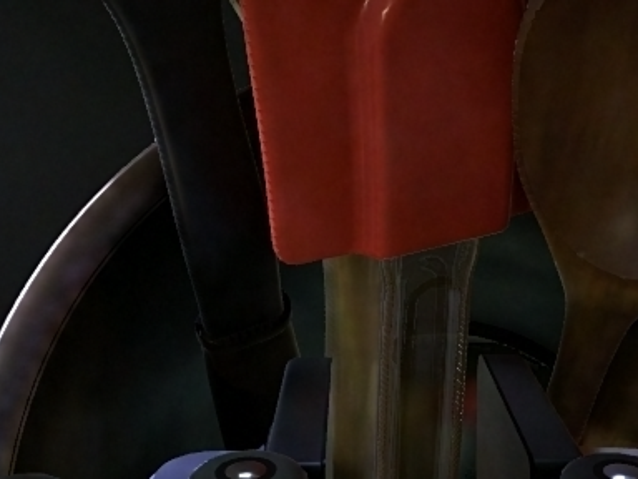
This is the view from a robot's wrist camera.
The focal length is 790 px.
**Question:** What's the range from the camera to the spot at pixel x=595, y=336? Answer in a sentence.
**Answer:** By my estimate, the spot at pixel x=595, y=336 is 13.0 cm from the camera.

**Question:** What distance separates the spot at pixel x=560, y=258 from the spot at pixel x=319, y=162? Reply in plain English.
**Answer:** Straight-line distance, the spot at pixel x=560, y=258 to the spot at pixel x=319, y=162: 4.3 cm.

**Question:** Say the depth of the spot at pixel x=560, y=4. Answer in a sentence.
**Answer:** The spot at pixel x=560, y=4 lies at roughly 9.9 cm from the camera.

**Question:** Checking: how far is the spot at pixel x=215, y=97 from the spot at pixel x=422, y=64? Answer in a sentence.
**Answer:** The actual distance between the spot at pixel x=215, y=97 and the spot at pixel x=422, y=64 is close to 3.4 cm.

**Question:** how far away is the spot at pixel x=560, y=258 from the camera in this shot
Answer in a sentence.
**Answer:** The estimated depth of the spot at pixel x=560, y=258 from the camera is 12.6 cm.

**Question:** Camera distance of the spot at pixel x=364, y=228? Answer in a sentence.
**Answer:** The spot at pixel x=364, y=228 is at a depth of 12.2 cm.

